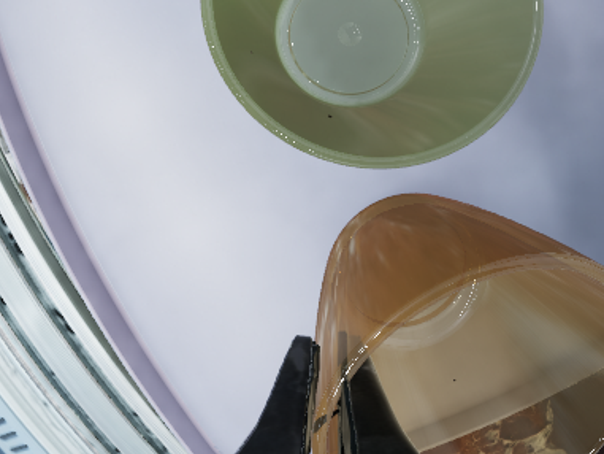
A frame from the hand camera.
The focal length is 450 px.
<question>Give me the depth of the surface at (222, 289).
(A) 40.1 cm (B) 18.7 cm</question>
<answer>(B) 18.7 cm</answer>
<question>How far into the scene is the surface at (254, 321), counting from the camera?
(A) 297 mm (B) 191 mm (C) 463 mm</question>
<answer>(B) 191 mm</answer>
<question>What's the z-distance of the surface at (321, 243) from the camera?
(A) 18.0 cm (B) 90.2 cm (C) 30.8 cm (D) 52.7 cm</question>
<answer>(A) 18.0 cm</answer>
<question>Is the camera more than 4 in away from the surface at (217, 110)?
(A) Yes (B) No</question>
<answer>(A) Yes</answer>
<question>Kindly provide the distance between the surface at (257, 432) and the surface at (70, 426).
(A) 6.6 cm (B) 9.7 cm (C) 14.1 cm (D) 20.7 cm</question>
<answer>(D) 20.7 cm</answer>
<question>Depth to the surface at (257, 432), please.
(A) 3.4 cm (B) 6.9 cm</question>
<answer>(B) 6.9 cm</answer>
